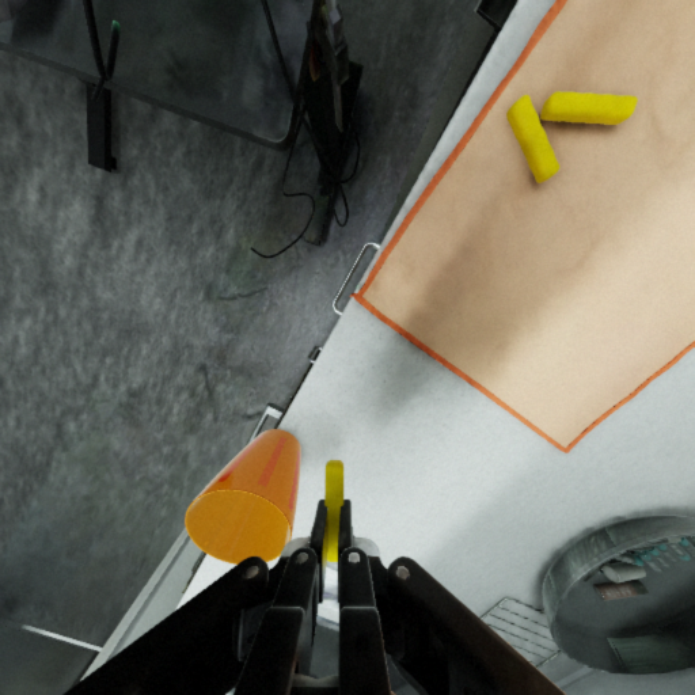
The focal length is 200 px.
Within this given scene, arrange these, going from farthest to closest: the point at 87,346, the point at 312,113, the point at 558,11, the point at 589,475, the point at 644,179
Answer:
the point at 87,346 → the point at 312,113 → the point at 589,475 → the point at 644,179 → the point at 558,11

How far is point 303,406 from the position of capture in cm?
20.9

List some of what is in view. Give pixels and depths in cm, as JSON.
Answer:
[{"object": "orange cup", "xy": [232, 508], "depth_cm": 18.4}, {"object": "yellow fry", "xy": [599, 113], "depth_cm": 13.0}]

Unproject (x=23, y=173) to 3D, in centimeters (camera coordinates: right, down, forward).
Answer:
(-146.4, -78.9, 91.1)

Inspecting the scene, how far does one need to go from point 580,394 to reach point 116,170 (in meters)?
1.667

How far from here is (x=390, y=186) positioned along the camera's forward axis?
2.924 feet

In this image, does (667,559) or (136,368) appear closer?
(667,559)

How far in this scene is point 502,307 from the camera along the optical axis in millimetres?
175

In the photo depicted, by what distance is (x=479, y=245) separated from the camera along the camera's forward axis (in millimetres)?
160

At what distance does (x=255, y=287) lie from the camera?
1.027 m

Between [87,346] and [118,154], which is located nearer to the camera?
[118,154]

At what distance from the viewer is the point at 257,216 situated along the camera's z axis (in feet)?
3.074

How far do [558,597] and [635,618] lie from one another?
0.619 feet

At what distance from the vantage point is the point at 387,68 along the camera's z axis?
78.2 centimetres

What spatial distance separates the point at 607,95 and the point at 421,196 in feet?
0.390

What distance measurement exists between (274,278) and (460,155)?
0.999 meters

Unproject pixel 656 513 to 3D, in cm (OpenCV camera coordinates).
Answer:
(36.4, 19.6, 23.7)

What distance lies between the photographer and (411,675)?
0.066 meters
